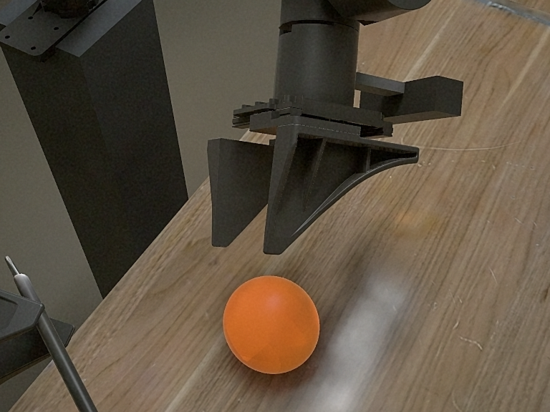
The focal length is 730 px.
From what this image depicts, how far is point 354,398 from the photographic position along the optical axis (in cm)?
58.6

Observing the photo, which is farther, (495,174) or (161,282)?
(495,174)

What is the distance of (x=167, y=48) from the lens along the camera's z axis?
215.4cm

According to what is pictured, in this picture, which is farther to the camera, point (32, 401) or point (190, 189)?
point (190, 189)

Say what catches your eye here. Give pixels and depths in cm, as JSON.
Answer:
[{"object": "orange", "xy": [278, 317], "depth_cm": 55.0}]

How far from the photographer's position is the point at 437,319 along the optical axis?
0.628 metres

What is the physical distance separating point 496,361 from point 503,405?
38mm

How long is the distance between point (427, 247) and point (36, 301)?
41.0 centimetres

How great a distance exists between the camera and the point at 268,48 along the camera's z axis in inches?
84.61

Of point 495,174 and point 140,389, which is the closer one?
point 140,389

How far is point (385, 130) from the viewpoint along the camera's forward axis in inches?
19.71

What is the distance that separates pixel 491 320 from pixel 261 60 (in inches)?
62.82

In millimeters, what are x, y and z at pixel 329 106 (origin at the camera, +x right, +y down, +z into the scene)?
(36, -65, 477)

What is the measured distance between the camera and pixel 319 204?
0.468m

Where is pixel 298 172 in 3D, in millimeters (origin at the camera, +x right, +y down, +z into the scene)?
(15, -21, 459)

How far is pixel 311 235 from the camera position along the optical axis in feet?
2.239

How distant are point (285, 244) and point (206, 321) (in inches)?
7.81

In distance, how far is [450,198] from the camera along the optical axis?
0.706 meters
